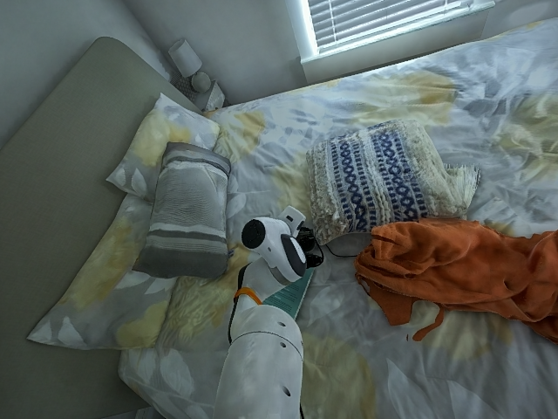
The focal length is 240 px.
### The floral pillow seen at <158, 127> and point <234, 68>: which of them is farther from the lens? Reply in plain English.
Point <234, 68>, it's more distant.

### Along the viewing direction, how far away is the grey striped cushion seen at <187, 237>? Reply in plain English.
931 millimetres or so.

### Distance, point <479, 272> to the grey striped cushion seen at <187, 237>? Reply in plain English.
My estimate is 951 millimetres.

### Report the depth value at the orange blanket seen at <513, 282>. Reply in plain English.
The orange blanket seen at <513, 282> sits about 617 millimetres away.

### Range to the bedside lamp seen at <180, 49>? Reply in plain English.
1546 millimetres.

